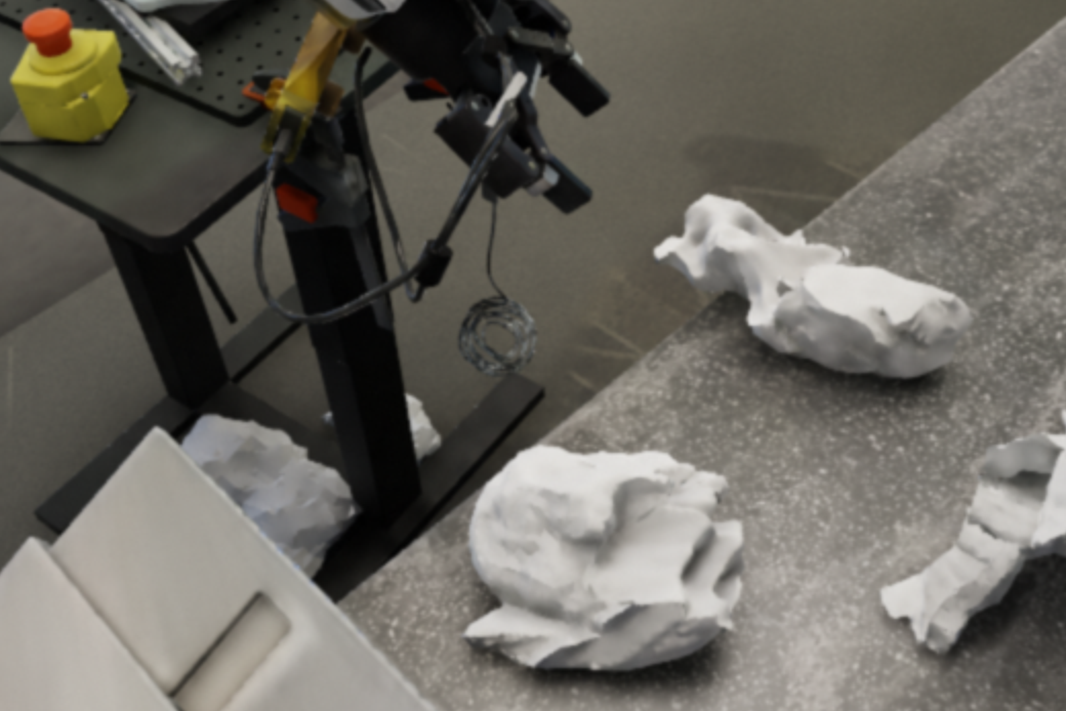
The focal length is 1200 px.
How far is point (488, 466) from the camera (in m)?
1.806
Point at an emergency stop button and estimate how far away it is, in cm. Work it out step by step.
Position in the image: (72, 66)
Edge pixels: (14, 73), (132, 100)
Apparent size = sqrt((132 - 14)**2 + (100 - 73)**2) = 121 px
True size ~ 10.3 cm
Depth = focal length * true size / apparent size = 1200 * 10.3 / 121 = 102.1 cm
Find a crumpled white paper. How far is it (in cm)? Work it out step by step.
Position in the image: (804, 306)
Edge pixels: (669, 237), (951, 359)
Apparent size = sqrt((951 - 669)**2 + (359 - 237)**2) = 307 px
True size ~ 18.9 cm
Depth = focal length * true size / apparent size = 1200 * 18.9 / 307 = 73.9 cm
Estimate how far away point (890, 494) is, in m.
0.688
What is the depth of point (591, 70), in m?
2.404
